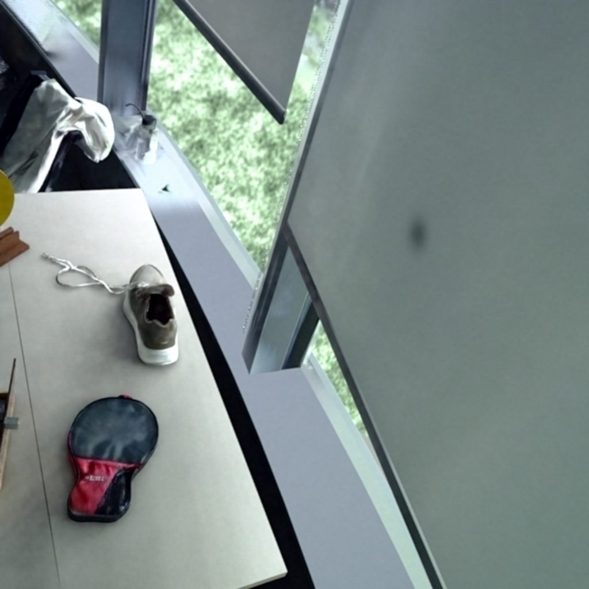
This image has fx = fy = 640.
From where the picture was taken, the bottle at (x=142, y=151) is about 2.51m away.
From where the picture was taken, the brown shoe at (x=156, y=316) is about 1.51m away.
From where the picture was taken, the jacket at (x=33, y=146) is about 2.00m away.
